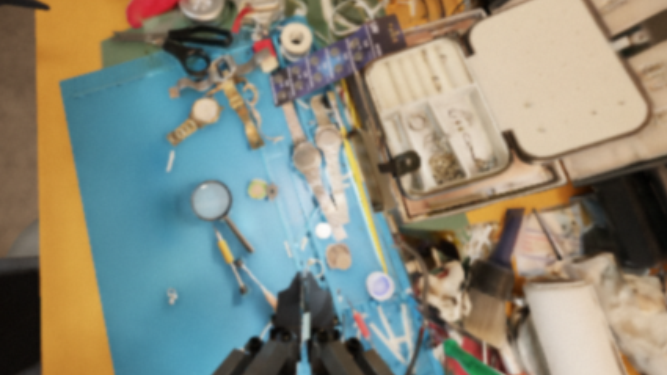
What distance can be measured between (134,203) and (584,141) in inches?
18.88

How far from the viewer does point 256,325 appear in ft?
1.077

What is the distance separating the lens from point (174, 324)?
316mm

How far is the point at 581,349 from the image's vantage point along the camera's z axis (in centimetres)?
30.8

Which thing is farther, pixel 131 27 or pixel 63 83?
pixel 131 27

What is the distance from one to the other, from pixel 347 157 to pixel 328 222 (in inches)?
3.53

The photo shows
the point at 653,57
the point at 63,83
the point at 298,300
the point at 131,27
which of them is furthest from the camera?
the point at 131,27

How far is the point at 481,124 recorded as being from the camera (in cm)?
30.9

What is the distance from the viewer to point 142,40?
1.188 feet

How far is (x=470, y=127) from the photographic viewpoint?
0.310 meters

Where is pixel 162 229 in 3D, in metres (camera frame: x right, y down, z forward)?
(-0.214, 0.053, 0.331)

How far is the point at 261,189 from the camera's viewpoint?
1.148 feet

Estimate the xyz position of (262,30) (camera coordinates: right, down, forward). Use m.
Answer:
(-0.100, -0.215, 0.373)

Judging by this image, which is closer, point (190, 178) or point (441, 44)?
point (441, 44)

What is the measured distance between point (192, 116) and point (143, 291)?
0.222m

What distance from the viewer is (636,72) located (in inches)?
10.88

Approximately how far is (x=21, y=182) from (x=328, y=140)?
52.84 inches
